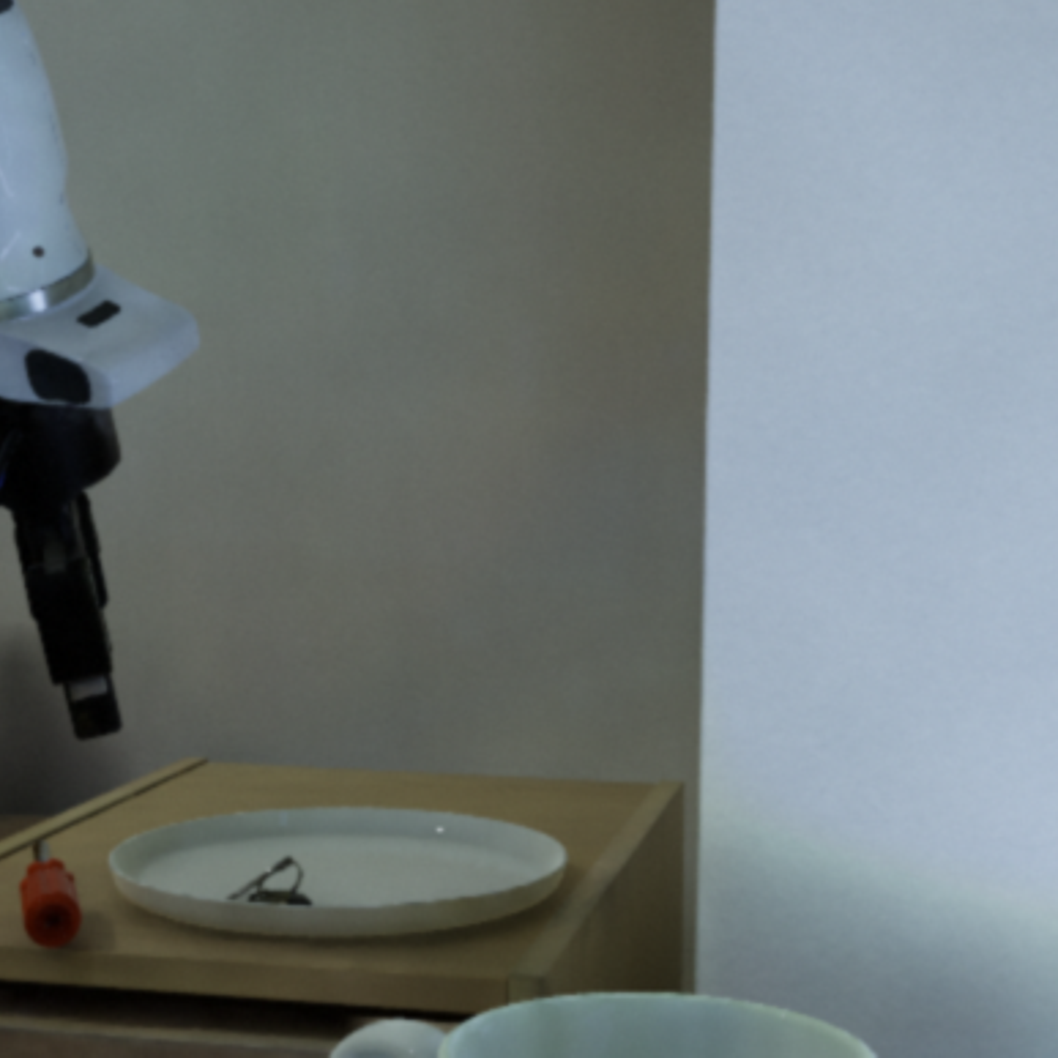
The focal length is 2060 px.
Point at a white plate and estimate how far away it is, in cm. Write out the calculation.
Position in the image: (373, 881)
Endpoints: (112, 870), (563, 870)
Size in the image = 563 - 112 = 451 px
Physical size ≈ 26.0 cm
Depth = focal length × physical size / size in the image = 2060 × 26.0 / 451 = 118.8 cm
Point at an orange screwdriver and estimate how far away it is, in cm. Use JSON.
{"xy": [47, 917], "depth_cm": 105.4}
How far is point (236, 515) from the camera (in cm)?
180.8
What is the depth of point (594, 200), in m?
1.75
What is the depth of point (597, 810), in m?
1.43
